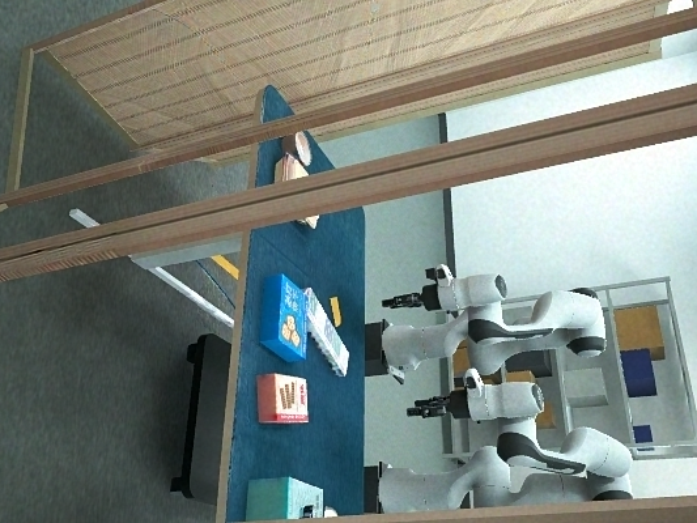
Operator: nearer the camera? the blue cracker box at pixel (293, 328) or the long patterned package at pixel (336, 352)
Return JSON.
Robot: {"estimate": "blue cracker box"}
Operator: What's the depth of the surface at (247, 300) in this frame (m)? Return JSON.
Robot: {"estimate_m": 1.59}
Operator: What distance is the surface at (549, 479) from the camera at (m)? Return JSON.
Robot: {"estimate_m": 2.04}
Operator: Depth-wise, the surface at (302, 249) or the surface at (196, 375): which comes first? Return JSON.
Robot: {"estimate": "surface at (302, 249)"}
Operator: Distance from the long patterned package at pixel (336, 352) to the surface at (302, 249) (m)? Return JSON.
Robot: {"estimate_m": 0.30}
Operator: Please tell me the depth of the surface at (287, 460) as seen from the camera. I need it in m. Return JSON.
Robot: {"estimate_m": 1.64}
